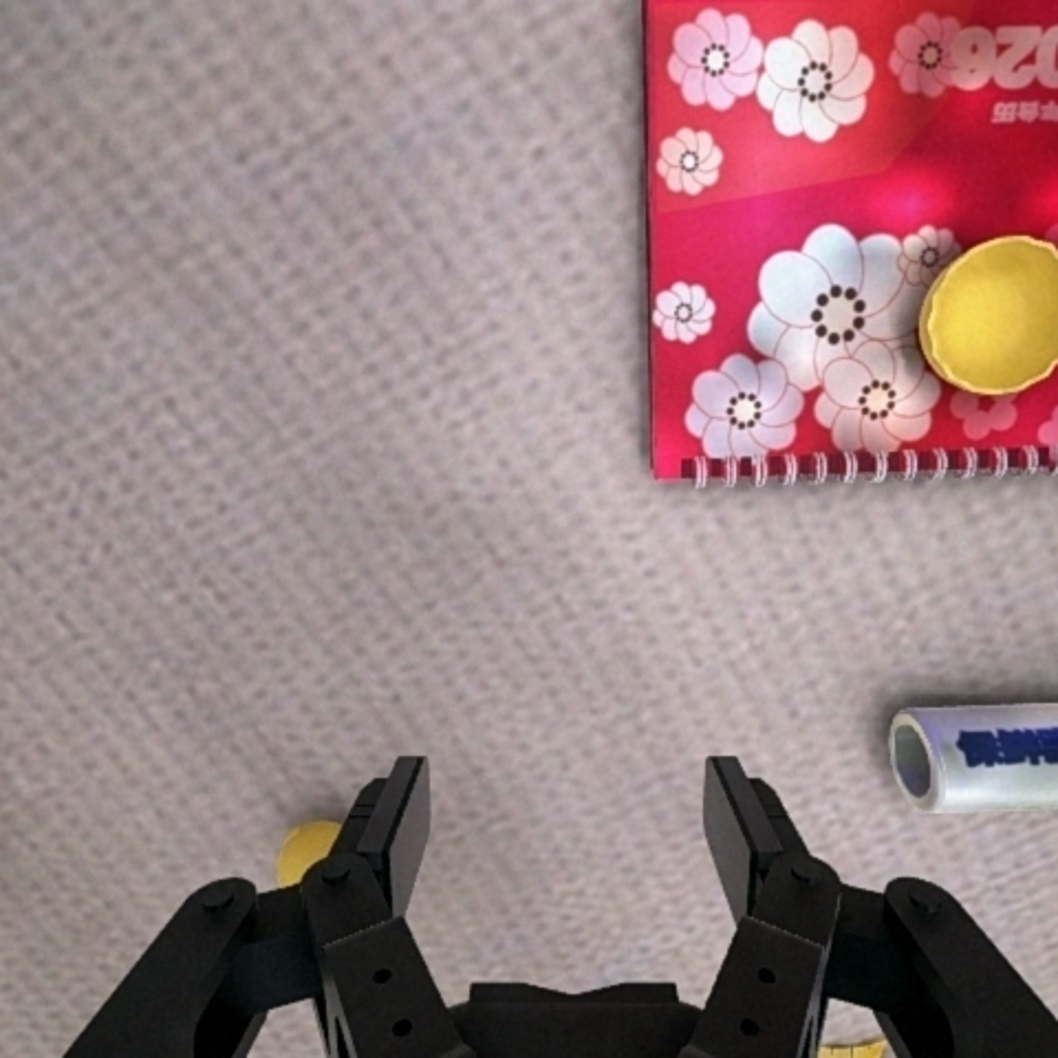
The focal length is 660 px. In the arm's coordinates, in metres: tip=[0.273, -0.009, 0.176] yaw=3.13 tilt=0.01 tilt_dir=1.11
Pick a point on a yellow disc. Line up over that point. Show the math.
Yellow disc: pixel (1026, 329)
Where the gripper would land: (564, 638)
Error right in the picture ≈ 0.154 m
Error up in the picture ≈ 0.117 m
Picture right, in the arm's axes = (cos(yaw), sin(yaw)) = (cos(3.13), sin(3.13)) = (-1.000, 0.012)
Picture up, in the arm's axes = (-sin(yaw), cos(yaw)) = (-0.012, -1.000)
Move = error right * picture right + error up * picture up = 0.154 * (-1.000, 0.012) + 0.117 * (-0.012, -1.000) = (-0.155, -0.115) m
New position = tip + move = (0.273, -0.009) + (-0.155, -0.115) = (0.118, -0.124) m
Length of the move = sqrt((-0.155)^2 + (-0.115)^2) = 0.193 m
Lined up already (within 0.02 m)? 0.193 >= 0.02, so no
